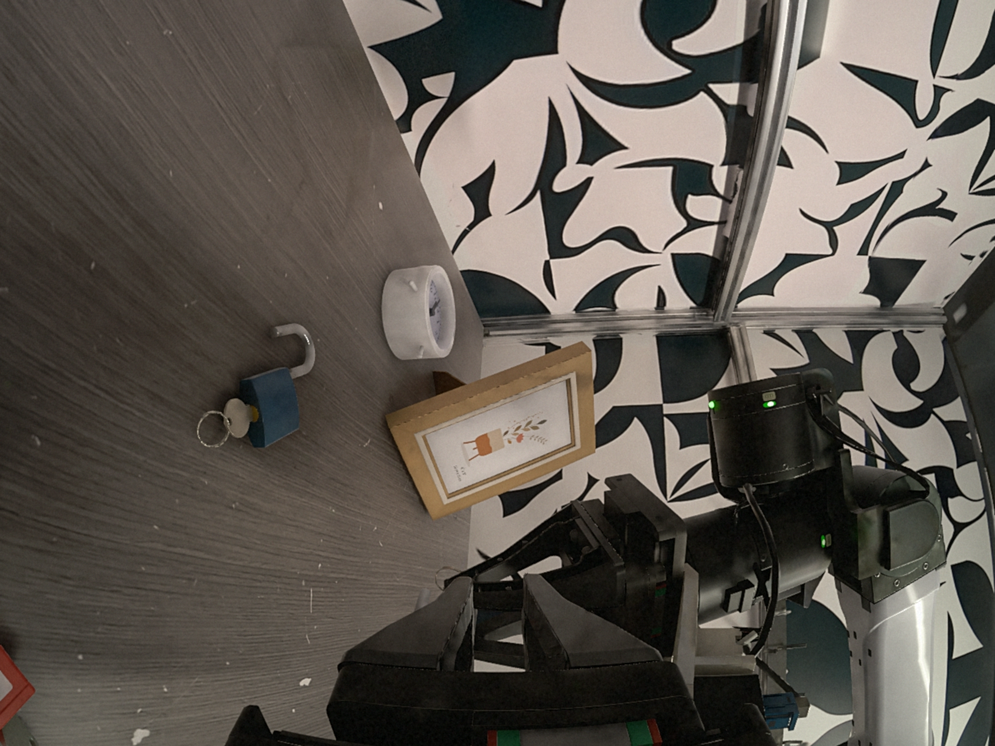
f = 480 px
The gripper's remaining advance to be level with the blue padlock at 277,387 is 0.094m.
The gripper's remaining advance to be level with the white round clock is 0.262m.
The gripper's remaining advance to be level with the spot at 183,143 is 0.055m.
The gripper's remaining advance to be level with the spot at 411,531 is 0.268m.
The gripper's remaining advance to be level with the spot at 274,38 is 0.130m.
The TCP must translate sideways to align with the blue padlock at 277,387, by 0.120m to the left.
